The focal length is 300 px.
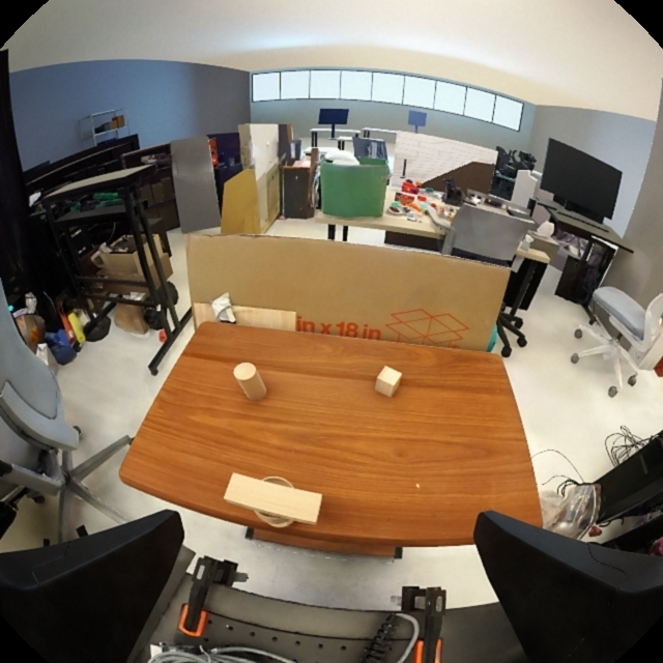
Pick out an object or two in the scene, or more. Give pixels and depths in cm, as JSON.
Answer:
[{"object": "wooden cube", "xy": [386, 379], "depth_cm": 43.3}, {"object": "green bin", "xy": [369, 177], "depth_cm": 132.5}, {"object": "cardboard backdrop", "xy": [383, 312], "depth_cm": 53.1}, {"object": "office chair", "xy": [646, 335], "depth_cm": 99.0}, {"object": "wooden cylinder", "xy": [241, 370], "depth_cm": 39.6}, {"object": "wooden rectangular block", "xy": [256, 499], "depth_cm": 24.3}]

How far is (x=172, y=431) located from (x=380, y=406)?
12.24 inches

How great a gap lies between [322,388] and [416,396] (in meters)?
0.147

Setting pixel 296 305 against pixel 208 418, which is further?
pixel 296 305

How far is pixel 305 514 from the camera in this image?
0.235 metres

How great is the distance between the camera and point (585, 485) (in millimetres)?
813

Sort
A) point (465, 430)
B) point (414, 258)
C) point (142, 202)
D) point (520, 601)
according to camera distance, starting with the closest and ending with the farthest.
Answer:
1. point (520, 601)
2. point (465, 430)
3. point (414, 258)
4. point (142, 202)

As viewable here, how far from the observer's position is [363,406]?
0.431 meters

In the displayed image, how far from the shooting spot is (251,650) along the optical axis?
0.180 meters

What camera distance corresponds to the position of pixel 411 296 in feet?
1.673

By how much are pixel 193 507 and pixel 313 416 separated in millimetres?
209

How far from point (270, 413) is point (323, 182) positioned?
50.56 inches

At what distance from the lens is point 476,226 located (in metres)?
1.231

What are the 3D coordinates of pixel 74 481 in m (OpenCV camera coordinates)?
(-0.976, 0.567, 0.738)

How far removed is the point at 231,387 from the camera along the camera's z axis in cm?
44.6

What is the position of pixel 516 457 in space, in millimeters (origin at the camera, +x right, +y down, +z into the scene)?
(274, 186, 359)

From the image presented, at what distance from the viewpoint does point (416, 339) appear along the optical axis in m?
0.547

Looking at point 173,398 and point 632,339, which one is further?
point 632,339
